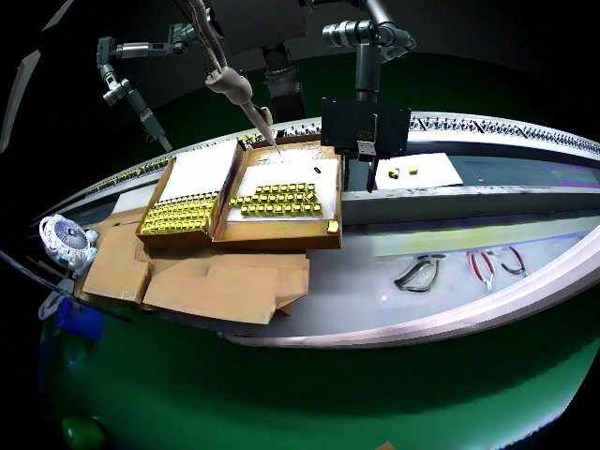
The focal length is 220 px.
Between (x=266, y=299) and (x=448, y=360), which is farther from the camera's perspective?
(x=448, y=360)

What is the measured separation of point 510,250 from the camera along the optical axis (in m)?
0.43

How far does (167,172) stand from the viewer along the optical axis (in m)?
0.66

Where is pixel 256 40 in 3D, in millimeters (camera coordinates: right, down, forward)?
(-169, -713, 645)

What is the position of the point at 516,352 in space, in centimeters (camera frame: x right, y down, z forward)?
(120.4, 70.8, 66.8)

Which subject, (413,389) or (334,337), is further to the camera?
(413,389)

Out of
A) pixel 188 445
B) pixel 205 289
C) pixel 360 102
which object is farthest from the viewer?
pixel 188 445

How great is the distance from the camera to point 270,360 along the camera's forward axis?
1.03 metres

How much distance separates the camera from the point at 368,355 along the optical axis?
93.9 centimetres

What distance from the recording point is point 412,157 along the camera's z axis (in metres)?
0.57

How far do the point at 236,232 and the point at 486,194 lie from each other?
638 millimetres

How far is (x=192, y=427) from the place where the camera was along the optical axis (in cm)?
83.4

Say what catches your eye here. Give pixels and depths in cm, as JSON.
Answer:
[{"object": "red side cutters", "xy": [472, 260], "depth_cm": 45.9}, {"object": "white desk fan", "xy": [60, 245], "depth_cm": 47.2}, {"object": "brown cardboard tray", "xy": [175, 240], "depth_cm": 50.3}, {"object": "white foam sheet", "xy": [281, 173], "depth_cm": 58.0}, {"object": "flat brown cardboard", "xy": [174, 284], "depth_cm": 47.0}]

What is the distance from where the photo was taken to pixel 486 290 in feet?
1.34

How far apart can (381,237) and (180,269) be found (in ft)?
1.72

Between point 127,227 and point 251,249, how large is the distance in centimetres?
52.6

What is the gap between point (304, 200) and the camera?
500mm

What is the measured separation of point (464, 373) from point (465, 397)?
0.14m
